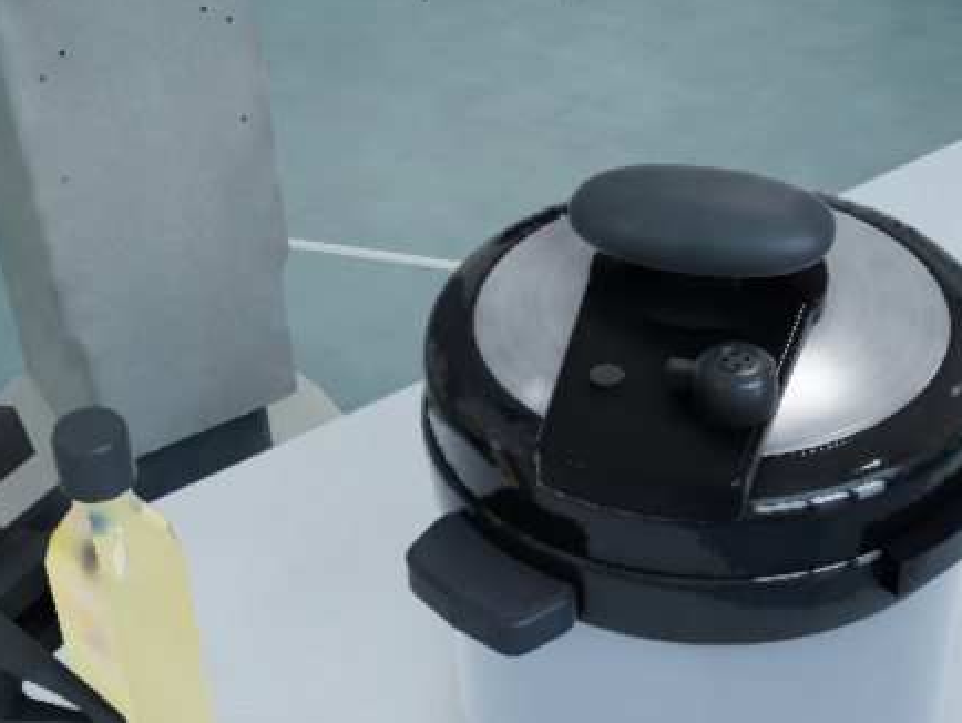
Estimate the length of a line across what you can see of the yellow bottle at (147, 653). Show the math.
Actual size ≈ 5.4 cm
Opposite edges: (74, 671), (199, 641)
Apparent size = √((199 - 74)² + (671 - 641)²) = 129 px
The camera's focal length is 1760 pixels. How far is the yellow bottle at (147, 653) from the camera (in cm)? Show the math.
Depth = focal length · actual size / apparent size = 1760 · 5.4 / 129 = 73.7 cm
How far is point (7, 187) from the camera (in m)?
1.246
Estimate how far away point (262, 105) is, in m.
1.241
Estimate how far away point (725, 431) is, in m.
0.686
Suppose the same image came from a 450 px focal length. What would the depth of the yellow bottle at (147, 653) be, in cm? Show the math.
Depth = focal length · actual size / apparent size = 450 · 5.4 / 129 = 18.8 cm
